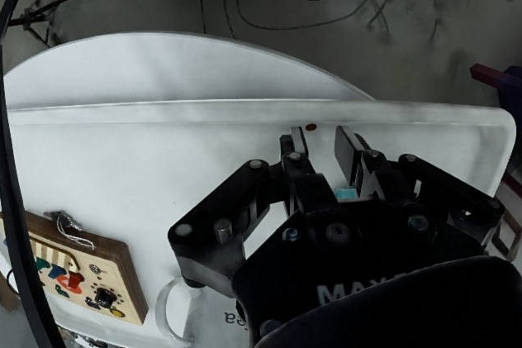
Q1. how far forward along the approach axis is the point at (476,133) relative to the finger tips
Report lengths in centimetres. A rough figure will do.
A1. 2 cm

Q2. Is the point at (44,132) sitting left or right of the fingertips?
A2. Left

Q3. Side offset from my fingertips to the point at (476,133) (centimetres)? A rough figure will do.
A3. Right: 16 cm

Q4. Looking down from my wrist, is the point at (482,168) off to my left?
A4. No

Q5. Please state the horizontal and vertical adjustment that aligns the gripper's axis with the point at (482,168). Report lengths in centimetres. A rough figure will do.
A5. Right: 17 cm, down: 3 cm

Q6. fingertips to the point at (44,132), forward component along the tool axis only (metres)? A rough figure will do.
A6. 0.02 m

